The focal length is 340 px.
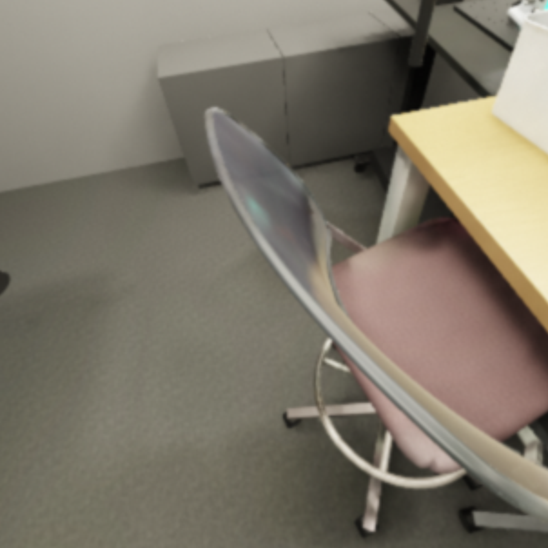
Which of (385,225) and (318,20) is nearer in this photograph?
(385,225)

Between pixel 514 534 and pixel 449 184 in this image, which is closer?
pixel 449 184

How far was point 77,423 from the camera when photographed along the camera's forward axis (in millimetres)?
1368

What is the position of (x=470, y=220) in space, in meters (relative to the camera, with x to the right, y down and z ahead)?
(0.290, -0.085, 0.494)

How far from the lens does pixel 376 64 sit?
1686 millimetres

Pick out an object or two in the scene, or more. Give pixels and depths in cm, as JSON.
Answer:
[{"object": "chair", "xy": [396, 331], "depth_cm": 65.3}]

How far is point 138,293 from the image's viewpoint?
66.94 inches

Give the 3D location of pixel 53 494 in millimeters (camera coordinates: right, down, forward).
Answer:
(-745, 729, 1240)

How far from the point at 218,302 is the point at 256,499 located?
785 millimetres

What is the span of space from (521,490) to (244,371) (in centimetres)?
132.6

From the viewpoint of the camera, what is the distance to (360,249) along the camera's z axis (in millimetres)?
769

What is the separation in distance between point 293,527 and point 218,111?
121.9 cm

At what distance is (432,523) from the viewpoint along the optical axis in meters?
1.100

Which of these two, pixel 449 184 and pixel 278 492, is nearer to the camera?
pixel 449 184

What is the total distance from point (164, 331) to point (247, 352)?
1.307 feet

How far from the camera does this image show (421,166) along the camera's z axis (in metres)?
0.585

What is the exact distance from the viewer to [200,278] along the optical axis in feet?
5.642

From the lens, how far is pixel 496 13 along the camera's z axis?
93.4cm
